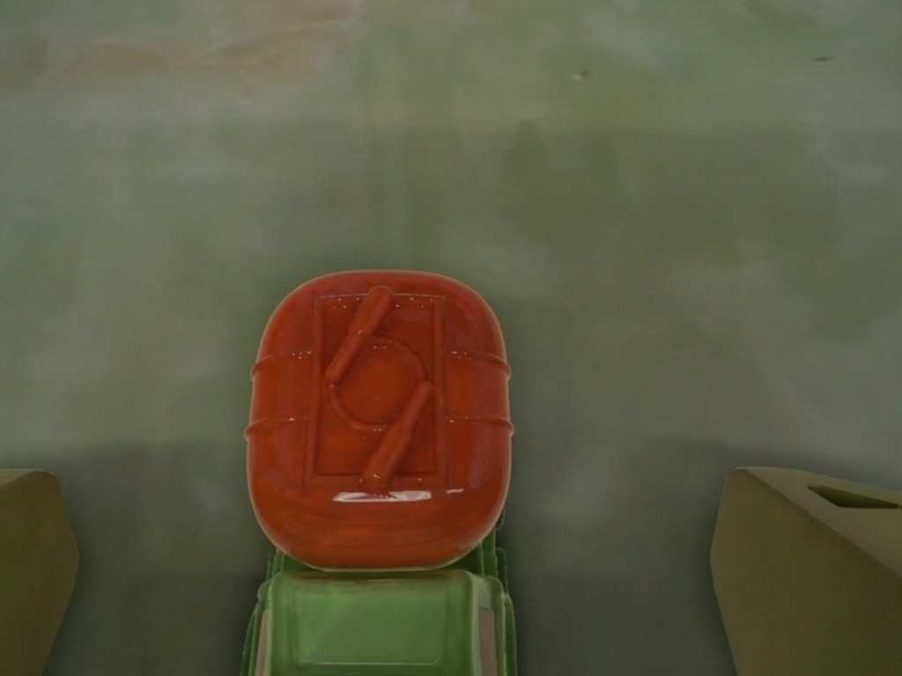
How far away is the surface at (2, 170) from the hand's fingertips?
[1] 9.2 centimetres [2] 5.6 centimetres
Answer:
[1] 9.2 centimetres
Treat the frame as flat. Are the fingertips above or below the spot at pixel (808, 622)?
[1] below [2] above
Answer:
[2] above
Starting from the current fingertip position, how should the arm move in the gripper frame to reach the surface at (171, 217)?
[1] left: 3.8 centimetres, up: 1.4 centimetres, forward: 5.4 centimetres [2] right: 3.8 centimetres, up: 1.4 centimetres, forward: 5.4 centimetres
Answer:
[1] left: 3.8 centimetres, up: 1.4 centimetres, forward: 5.4 centimetres
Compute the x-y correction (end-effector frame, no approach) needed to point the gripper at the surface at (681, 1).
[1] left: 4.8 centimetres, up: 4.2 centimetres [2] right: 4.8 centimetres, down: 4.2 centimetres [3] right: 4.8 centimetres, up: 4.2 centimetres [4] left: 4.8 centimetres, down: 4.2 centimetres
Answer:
[3] right: 4.8 centimetres, up: 4.2 centimetres
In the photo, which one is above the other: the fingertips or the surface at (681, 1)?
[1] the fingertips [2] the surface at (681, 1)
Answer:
[2] the surface at (681, 1)
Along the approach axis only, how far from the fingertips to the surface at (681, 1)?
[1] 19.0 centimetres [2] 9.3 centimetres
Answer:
[2] 9.3 centimetres
